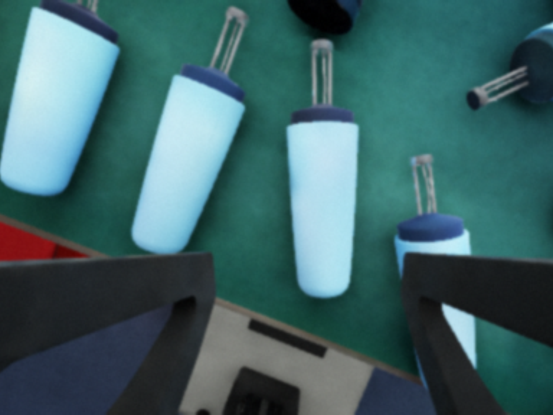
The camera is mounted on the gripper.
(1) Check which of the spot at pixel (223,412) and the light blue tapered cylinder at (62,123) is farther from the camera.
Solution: The spot at pixel (223,412).
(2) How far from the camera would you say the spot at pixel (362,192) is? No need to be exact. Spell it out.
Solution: Eighteen centimetres.
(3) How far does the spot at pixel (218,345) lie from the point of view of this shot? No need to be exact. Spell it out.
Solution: Seventy-nine centimetres.
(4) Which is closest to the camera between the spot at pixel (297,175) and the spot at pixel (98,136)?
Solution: The spot at pixel (297,175).
